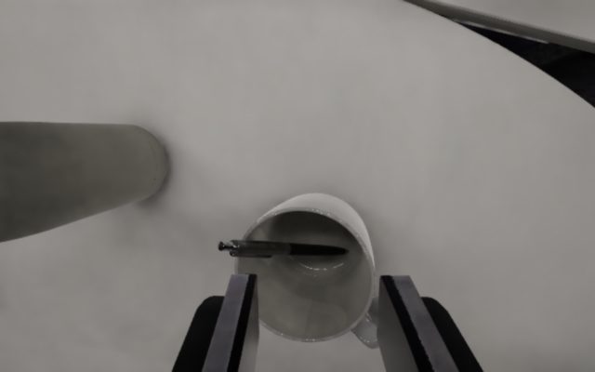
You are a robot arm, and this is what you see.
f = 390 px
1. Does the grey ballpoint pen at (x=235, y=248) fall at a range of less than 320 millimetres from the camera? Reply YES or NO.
YES
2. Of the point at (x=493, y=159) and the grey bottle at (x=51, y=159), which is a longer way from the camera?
point at (x=493, y=159)
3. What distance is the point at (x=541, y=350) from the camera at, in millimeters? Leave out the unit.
329
